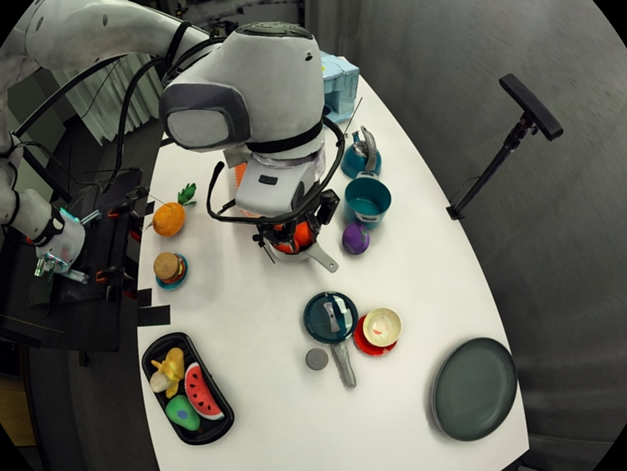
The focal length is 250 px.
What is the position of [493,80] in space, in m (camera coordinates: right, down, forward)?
(0.743, -0.637, 0.710)

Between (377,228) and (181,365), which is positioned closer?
(181,365)

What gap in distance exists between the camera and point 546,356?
692 mm

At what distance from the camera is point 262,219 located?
0.736 ft

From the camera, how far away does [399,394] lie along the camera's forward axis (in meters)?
0.438

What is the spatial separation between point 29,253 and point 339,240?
4.002 feet

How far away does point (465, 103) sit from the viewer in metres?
0.925

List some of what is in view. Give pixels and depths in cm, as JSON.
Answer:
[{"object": "small can", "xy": [319, 356], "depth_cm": 43.1}, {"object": "dark grey pan", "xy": [460, 394], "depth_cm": 41.9}, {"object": "black saucepan", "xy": [312, 249], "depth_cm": 51.9}, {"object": "teal pot", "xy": [369, 206], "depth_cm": 65.9}, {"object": "orange plush fruit", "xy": [170, 222], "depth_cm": 56.7}, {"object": "green plush", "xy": [181, 405], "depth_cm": 37.2}]

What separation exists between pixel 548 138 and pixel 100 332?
1.068 metres

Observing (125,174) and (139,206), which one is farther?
(139,206)

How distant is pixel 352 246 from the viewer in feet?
1.832

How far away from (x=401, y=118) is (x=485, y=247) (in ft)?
3.158

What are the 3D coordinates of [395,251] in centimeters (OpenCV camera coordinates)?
(20.3, 3.9, 59.8)

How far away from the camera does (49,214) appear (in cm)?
38.7

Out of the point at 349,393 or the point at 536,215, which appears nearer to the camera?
the point at 349,393

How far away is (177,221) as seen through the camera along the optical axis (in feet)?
1.909

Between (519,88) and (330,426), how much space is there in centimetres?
77.4

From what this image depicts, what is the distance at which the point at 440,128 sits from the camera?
1172 mm
